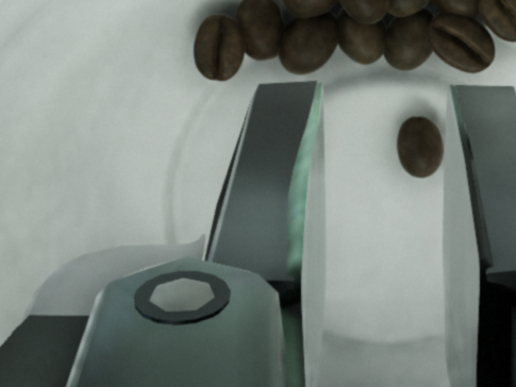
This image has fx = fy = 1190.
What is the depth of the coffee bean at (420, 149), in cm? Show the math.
Real span ≈ 1.0 cm
Opposite edges: (420, 116), (420, 178)
Span in the image = 178 - 116 = 62 px
Distance = focal length · real span / span in the image = 1190 · 1.0 / 62 = 19.2 cm
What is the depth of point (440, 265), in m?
0.203
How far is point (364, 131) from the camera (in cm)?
19.3
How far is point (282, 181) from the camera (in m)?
0.093
